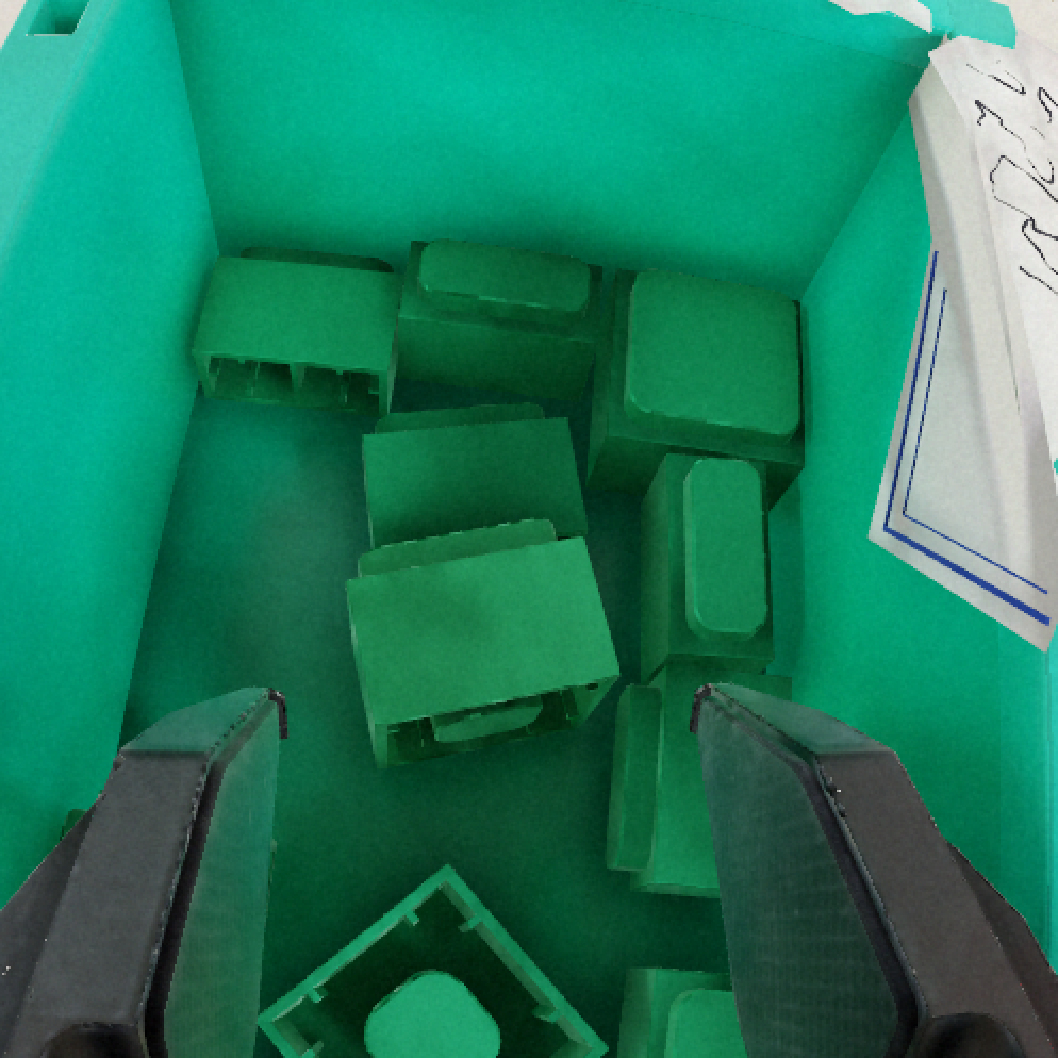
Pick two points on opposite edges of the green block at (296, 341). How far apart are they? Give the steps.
True size ≈ 2.6 cm
Edges: (289, 406), (306, 251)
Size in pixels = √((306 − 289)² + (406 − 251)²) = 156 px
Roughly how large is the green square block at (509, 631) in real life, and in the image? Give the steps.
True size ≈ 3.1 cm
Edges: (355, 662), (604, 613)
Size in pixels = √((604 − 355)² + (662 − 613)²) = 254 px
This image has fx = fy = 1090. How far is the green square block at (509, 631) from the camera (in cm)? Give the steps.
Distance from the camera = focal length × true size ÷ size in pixels = 1090 × 3.1 ÷ 254 = 13.3 cm
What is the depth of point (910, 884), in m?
0.062
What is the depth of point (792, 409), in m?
0.156
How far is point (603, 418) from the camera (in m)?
0.163
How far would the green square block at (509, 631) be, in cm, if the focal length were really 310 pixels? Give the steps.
Distance from the camera = focal length × true size ÷ size in pixels = 310 × 3.1 ÷ 254 = 3.8 cm
